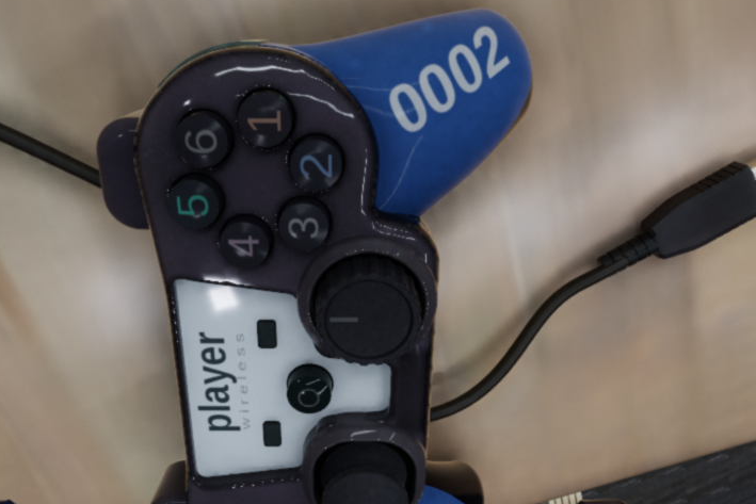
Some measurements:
The separation between the fingertips and the spot at <431, 318> measures 39 mm.
Measured against the claw, the usb plug near <728, 191> lies right.
To be level with the black cable near <582, 279>, the gripper must still advance 69 mm.
Lining the jaws up with the black cable near <582, 279> requires a translation of 74 mm right and 9 mm up.
For the fingertips to be even with the usb plug near <728, 191>, the arm must advance 70 mm.
The side of the gripper that the spot at <39, 381> is on is the left.
The approach-axis offset between the TCP and the spot at <39, 381> is 62 mm.
